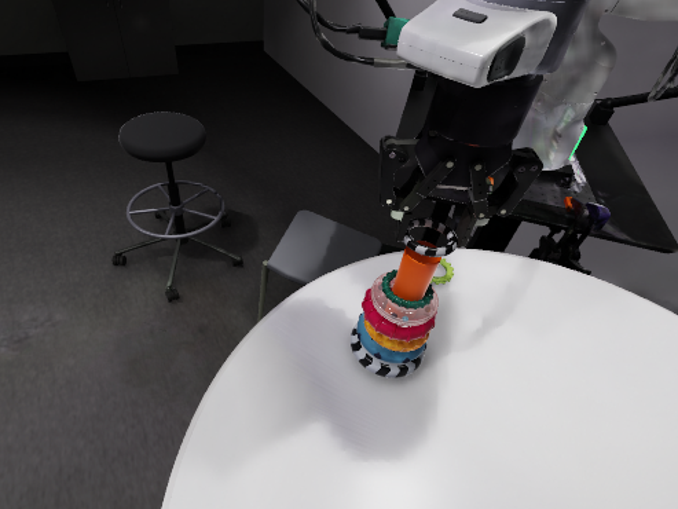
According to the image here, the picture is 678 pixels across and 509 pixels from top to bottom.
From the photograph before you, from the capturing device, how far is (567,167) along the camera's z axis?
0.948 meters

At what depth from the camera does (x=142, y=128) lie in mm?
1643

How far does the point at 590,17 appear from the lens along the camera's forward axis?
0.763 meters

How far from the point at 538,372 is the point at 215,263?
5.928ft

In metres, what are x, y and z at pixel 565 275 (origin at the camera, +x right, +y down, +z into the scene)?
(0.406, 0.042, 0.758)

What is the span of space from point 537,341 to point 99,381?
162.0 cm

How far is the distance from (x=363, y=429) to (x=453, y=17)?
42.8cm

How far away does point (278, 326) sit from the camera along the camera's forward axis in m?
0.579

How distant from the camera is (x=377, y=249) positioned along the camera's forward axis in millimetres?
1690

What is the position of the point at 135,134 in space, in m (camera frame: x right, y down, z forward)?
(-0.847, -0.493, 1.607)

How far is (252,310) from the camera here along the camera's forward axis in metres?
1.918

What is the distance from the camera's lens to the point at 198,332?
5.831 feet

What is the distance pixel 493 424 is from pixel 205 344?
4.833 feet

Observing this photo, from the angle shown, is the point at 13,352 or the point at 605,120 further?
the point at 13,352

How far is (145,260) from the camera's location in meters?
2.053

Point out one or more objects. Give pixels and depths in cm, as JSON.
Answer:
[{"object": "high stool", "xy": [147, 142], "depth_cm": 157.4}, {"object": "translucent pink ring", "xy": [411, 315], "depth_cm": 47.2}, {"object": "red ring", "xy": [381, 323], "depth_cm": 48.8}]

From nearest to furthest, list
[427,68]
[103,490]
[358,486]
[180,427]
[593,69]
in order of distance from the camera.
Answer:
[427,68], [358,486], [593,69], [103,490], [180,427]
